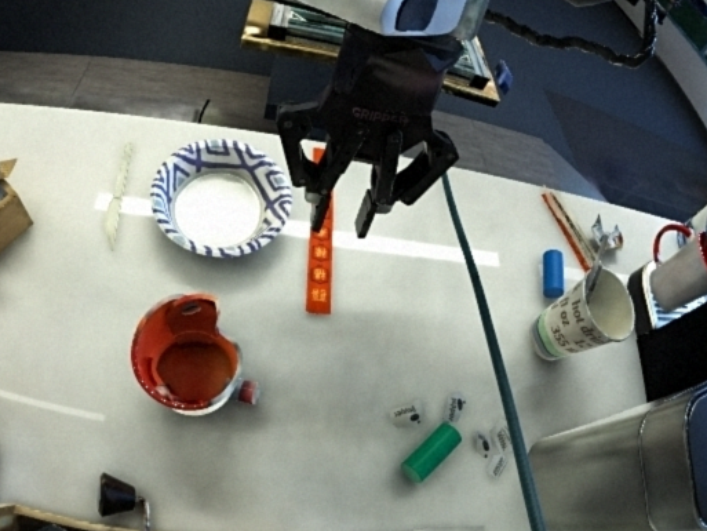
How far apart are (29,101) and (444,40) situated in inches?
73.84

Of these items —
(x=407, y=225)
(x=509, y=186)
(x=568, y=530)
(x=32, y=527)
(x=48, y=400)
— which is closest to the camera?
(x=32, y=527)

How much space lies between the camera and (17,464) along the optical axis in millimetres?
291

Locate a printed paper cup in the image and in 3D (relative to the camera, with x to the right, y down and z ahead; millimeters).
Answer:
(550, 333), at (233, 83, 485)

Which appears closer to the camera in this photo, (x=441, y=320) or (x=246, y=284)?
(x=246, y=284)

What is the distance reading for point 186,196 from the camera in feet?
1.529

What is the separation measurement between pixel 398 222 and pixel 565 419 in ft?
1.082

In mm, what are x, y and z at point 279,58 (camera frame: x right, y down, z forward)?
(-286, -831, 1620)

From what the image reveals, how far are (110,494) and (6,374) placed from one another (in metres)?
0.161

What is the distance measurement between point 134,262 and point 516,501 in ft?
1.604

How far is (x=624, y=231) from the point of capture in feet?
2.278

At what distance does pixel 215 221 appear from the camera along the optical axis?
46.4 cm

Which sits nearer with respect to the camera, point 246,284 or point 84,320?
point 84,320

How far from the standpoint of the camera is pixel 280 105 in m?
0.287

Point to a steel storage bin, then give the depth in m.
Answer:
(582, 487), 0.361 m

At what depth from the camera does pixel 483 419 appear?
18.07 inches

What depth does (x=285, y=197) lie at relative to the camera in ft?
1.517

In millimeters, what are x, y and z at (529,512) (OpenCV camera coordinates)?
(110, 149, 225)

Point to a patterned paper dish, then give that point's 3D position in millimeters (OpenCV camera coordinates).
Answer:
(236, 217), at (-130, -53, 475)

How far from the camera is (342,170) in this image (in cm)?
30.5
